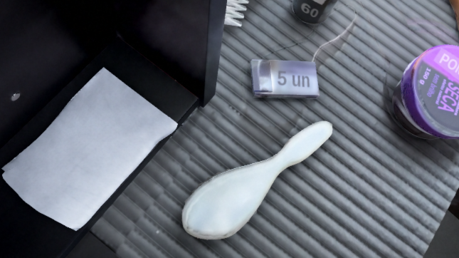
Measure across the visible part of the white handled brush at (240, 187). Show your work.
Physical size ~ 13.0 cm
Opposite edges: (188, 233), (313, 123)
Apparent size = sqrt((313 - 188)**2 + (233 - 123)**2) = 167 px
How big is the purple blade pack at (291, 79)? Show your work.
Physical size ~ 5.7 cm
Opposite edges: (250, 78), (317, 80)
Apparent size = sqrt((317 - 250)**2 + (80 - 78)**2) = 67 px
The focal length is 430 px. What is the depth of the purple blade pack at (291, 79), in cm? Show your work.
Distance = focal length * physical size / apparent size = 430 * 5.7 / 67 = 36.6 cm
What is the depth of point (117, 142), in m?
0.310
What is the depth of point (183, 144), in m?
0.336
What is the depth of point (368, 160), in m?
0.355
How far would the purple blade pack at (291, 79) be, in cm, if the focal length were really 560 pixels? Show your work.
Distance = focal length * physical size / apparent size = 560 * 5.7 / 67 = 47.6 cm
